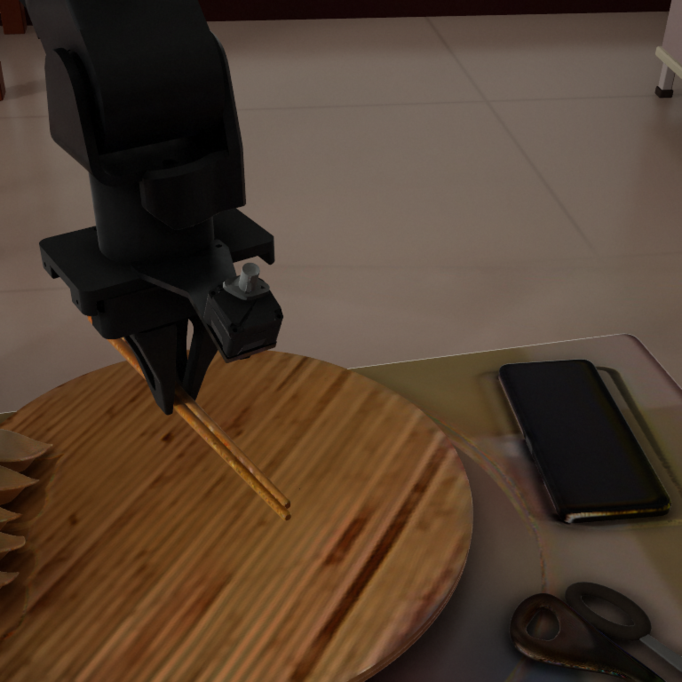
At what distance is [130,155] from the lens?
0.461 metres

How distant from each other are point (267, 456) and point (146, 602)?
0.460ft

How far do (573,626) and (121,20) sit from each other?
0.409 metres

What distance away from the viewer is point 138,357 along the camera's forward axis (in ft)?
1.760

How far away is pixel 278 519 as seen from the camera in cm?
62.2

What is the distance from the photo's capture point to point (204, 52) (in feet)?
1.446

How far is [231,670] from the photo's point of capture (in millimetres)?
527

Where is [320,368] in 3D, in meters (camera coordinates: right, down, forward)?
(-0.016, 0.021, 0.759)

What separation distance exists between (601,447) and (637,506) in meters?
0.060

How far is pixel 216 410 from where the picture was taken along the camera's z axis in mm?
717

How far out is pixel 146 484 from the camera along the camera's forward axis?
65.2 cm

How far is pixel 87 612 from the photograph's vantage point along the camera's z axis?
0.563 metres

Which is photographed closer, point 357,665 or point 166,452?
point 357,665

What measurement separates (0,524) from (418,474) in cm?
26.3

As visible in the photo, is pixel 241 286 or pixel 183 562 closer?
pixel 241 286

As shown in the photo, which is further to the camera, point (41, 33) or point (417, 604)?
point (417, 604)

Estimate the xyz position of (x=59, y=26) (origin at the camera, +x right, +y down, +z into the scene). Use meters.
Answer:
(-0.124, -0.139, 0.440)
